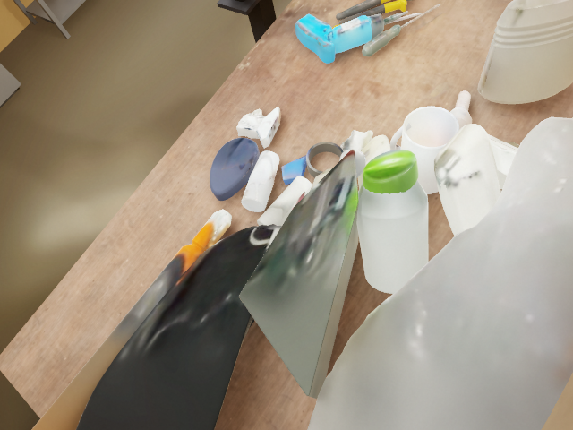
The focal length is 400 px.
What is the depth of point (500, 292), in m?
0.425
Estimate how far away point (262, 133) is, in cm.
83.9
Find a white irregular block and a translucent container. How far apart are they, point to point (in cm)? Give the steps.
White irregular block: at (259, 128), depth: about 84.9 cm
Translucent container: at (395, 238), depth: about 57.2 cm
Offset in the image plane: about 28.4 cm
Depth offset = 84.9 - 57.2 = 27.7 cm
Straight-line distance = sqrt(offset in the image plane^2 + depth offset^2) = sqrt(28.4^2 + 27.7^2) = 39.7 cm
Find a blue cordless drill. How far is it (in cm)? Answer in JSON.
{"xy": [328, 38], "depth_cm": 88.7}
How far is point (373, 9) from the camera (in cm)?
92.8
